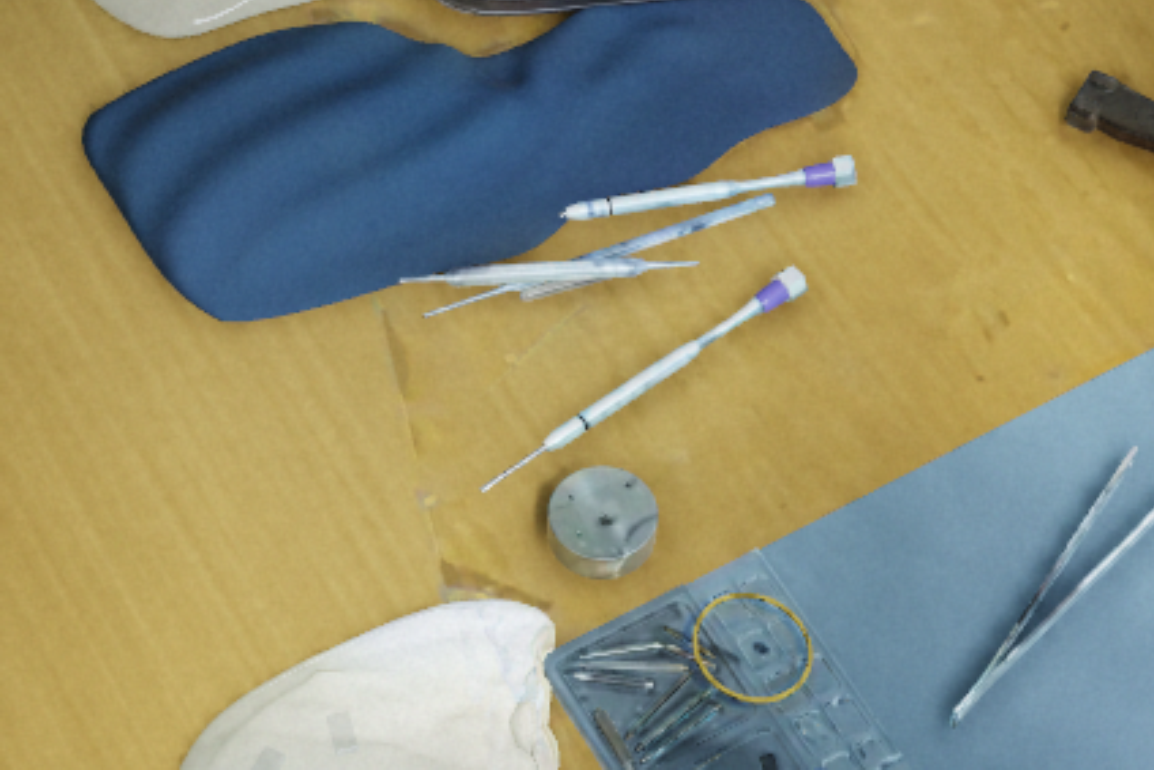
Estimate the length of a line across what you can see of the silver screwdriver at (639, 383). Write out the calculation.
Real size ≈ 11.2 cm
Edge pixels: (481, 489), (802, 275)
Apparent size = √((802 − 481)² + (489 − 275)²) = 386 px
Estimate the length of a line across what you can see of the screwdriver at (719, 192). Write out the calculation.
Real size ≈ 8.3 cm
Edge pixels: (571, 218), (854, 169)
Apparent size = √((854 − 571)² + (218 − 169)²) = 287 px
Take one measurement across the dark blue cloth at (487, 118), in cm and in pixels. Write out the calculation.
Real size ≈ 21.8 cm
Edge pixels: (119, 214), (832, 30)
Apparent size = √((832 − 119)² + (214 − 30)²) = 736 px
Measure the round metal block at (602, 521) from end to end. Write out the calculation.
Real size ≈ 3.1 cm
Edge pixels: (602, 465), (602, 578)
Apparent size = 578 − 465 = 113 px
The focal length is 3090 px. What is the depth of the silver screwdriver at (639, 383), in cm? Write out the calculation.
Distance from the camera = focal length × real size ÷ apparent size = 3090 × 11.2 ÷ 386 = 89.7 cm
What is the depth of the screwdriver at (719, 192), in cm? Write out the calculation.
Distance from the camera = focal length × real size ÷ apparent size = 3090 × 8.3 ÷ 287 = 89.4 cm
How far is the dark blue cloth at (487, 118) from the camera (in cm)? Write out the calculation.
Distance from the camera = focal length × real size ÷ apparent size = 3090 × 21.8 ÷ 736 = 91.5 cm
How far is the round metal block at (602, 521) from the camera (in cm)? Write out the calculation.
Distance from the camera = focal length × real size ÷ apparent size = 3090 × 3.1 ÷ 113 = 84.8 cm
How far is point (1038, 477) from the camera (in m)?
0.844
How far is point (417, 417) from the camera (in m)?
0.845
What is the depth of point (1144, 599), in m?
0.825
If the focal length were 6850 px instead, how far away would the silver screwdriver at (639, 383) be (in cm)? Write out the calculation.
Distance from the camera = focal length × real size ÷ apparent size = 6850 × 11.2 ÷ 386 = 198.8 cm
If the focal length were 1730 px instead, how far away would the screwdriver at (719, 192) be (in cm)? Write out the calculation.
Distance from the camera = focal length × real size ÷ apparent size = 1730 × 8.3 ÷ 287 = 50.0 cm
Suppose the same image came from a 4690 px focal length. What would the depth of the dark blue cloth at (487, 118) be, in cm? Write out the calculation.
Distance from the camera = focal length × real size ÷ apparent size = 4690 × 21.8 ÷ 736 = 138.9 cm
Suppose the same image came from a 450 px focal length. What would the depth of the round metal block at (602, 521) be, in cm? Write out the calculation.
Distance from the camera = focal length × real size ÷ apparent size = 450 × 3.1 ÷ 113 = 12.3 cm
